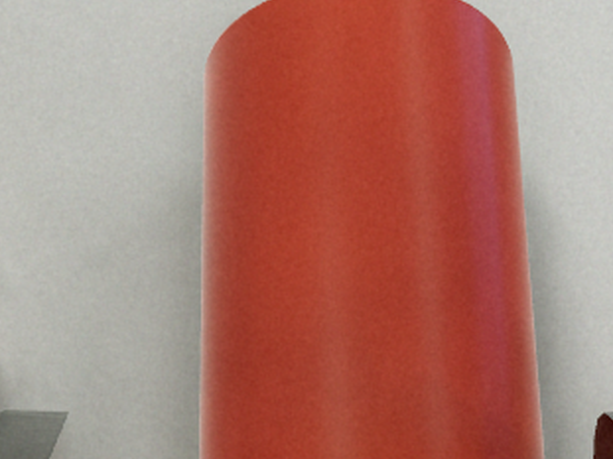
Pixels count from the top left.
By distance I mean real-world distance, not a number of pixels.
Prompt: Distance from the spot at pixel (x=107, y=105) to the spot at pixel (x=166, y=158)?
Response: ~1.0 cm.

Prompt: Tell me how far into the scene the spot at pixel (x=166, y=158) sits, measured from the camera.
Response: ~20.8 cm.

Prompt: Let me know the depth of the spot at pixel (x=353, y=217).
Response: ~16.7 cm.

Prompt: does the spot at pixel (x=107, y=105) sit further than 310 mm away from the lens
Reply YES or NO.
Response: NO.

